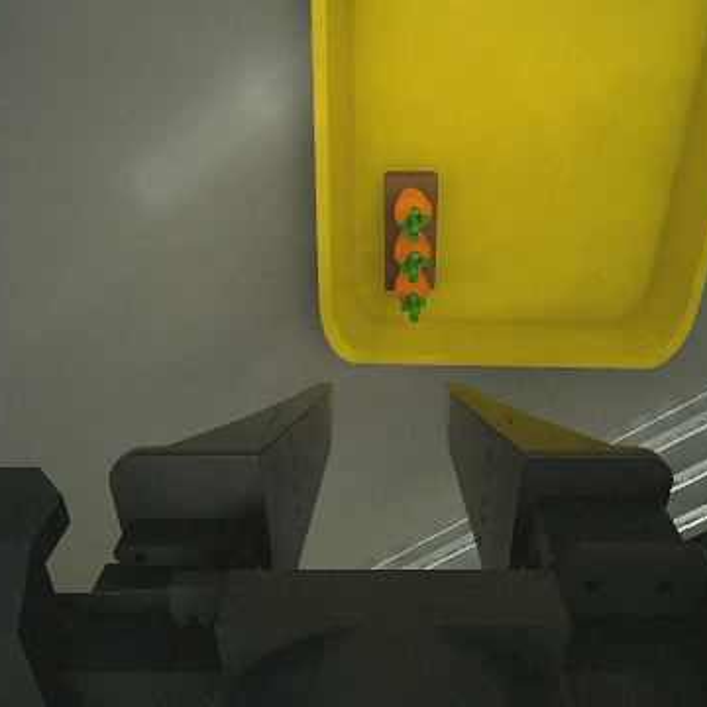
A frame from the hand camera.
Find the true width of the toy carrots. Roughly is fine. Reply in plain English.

It measures about 0.02 m.

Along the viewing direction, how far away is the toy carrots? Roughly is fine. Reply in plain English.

The camera is 0.24 m from the toy carrots.

